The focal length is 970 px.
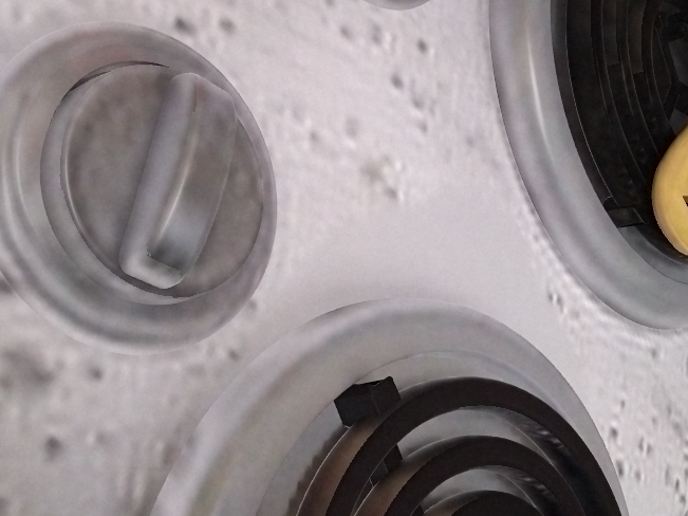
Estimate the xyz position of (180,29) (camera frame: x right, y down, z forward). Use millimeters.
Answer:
(-29, -40, 172)

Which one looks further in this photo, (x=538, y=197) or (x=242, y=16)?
(x=538, y=197)

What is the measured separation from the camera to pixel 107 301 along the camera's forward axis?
0.487ft

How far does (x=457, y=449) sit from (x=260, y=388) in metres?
0.040

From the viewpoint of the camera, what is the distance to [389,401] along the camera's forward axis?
170 millimetres

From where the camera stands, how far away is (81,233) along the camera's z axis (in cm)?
14.1

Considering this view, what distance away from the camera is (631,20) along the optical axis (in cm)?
25.3

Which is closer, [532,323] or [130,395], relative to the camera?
[130,395]

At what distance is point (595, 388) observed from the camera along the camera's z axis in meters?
0.243

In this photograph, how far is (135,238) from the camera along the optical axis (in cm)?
14.2

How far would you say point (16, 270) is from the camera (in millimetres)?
142

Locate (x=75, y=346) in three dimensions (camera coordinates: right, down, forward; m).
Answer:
(-0.041, 0.014, 0.150)

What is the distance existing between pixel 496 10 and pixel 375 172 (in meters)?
0.062

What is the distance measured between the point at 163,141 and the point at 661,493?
0.175m

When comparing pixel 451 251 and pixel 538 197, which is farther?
pixel 538 197

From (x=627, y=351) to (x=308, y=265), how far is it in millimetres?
111

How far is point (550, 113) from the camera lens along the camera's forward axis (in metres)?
0.229

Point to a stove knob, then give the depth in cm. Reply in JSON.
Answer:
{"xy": [136, 167], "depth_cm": 14.8}
